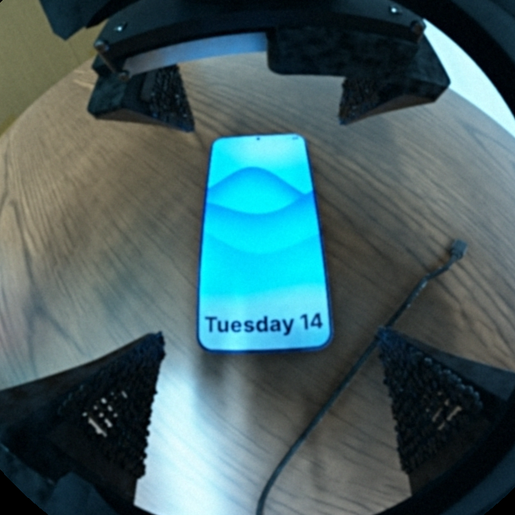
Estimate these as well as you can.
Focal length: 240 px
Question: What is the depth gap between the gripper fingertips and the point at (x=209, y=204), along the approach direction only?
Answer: 3.3 inches

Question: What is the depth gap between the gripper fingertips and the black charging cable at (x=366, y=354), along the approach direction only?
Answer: 0.4 inches

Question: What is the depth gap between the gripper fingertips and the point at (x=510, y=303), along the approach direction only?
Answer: 1.1 inches

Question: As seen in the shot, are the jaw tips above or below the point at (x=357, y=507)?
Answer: above

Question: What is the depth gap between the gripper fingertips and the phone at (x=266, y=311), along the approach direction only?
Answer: 1.4 inches

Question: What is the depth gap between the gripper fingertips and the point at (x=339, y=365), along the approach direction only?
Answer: 0.7 inches

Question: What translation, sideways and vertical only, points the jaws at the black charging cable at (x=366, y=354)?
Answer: 2.0 inches to the right, then 0.8 inches down

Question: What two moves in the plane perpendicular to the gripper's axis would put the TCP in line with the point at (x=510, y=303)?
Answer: 8.0 inches to the right, then 0.8 inches down

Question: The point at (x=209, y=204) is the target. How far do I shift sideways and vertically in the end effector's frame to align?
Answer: 1.6 inches to the left, then 1.7 inches up

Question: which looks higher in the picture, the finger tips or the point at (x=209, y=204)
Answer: the point at (x=209, y=204)

